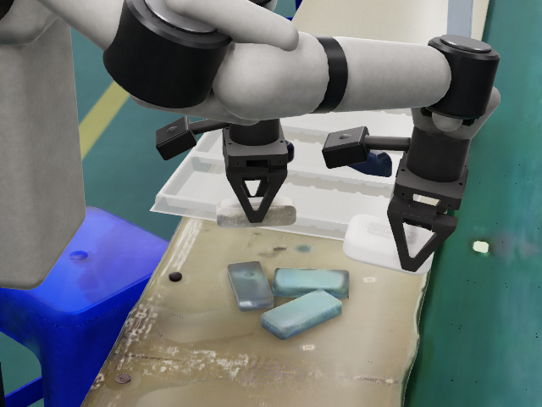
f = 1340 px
Input: Say which is nearer to the lens: the pale blue sponge seen at (325, 303) or pixel (518, 102). Reply in plain English.
Output: Looks like the pale blue sponge seen at (325, 303).
Input: How far does the camera sit from pixel (389, 235)? Round it. Reply in plain English.
Output: Depth: 1.4 m.
Input: The pale blue sponge seen at (325, 303) to pixel (454, 98), how far? Round it. Reply in plain English.
Output: Around 0.4 m, point to point.
Input: For this image, determine the depth of pixel (408, 178). Round it. Reply in plain English.
Output: Looks like 1.3 m.
